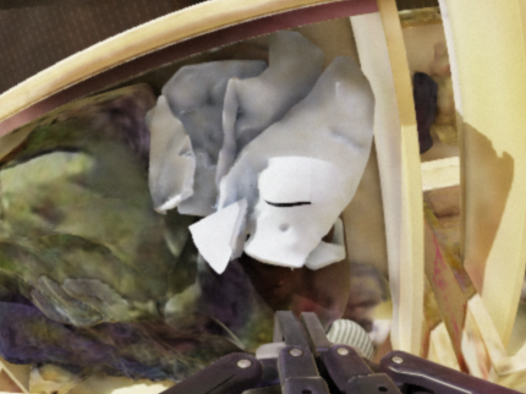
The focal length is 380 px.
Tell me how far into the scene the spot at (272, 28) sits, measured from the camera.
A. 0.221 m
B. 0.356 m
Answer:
A
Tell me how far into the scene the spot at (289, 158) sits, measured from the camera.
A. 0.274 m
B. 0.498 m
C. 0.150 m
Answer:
A
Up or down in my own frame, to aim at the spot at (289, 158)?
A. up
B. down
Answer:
A
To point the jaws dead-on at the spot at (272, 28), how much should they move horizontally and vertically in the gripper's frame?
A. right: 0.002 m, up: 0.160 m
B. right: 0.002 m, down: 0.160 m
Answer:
A
